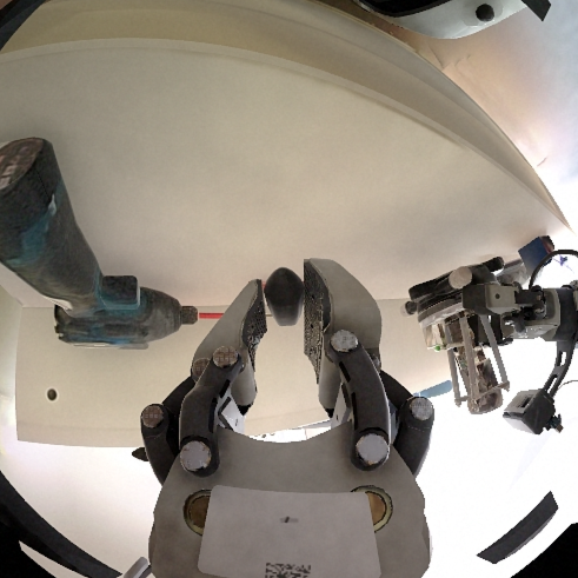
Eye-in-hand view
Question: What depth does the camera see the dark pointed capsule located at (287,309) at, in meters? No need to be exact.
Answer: 0.13 meters.

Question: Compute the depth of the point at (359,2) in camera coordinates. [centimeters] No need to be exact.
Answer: 36 centimeters.

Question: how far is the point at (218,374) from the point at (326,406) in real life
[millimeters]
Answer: 52 millimeters.

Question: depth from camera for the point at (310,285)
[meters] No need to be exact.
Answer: 0.10 meters.

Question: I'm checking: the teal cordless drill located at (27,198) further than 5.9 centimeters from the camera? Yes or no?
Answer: Yes.

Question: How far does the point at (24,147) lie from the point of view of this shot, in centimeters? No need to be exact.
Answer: 7 centimeters.

